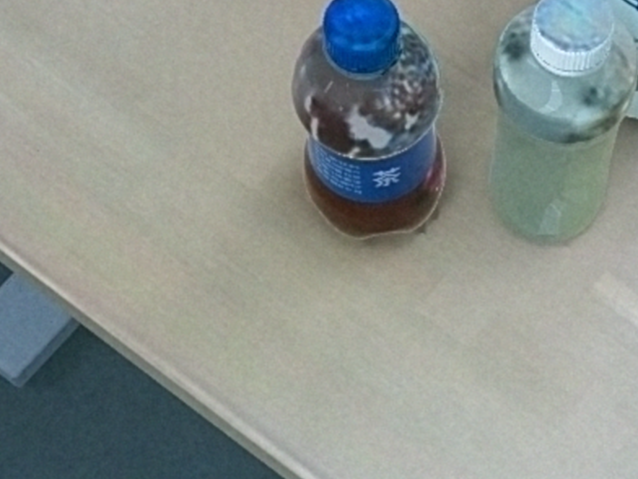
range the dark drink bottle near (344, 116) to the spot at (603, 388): 18.0 centimeters
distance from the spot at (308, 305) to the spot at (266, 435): 6.4 centimeters
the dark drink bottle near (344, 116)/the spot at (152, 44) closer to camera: The dark drink bottle near (344, 116)
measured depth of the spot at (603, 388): 78.8 centimeters
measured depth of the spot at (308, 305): 81.2 centimeters
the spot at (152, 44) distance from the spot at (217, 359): 16.7 centimeters
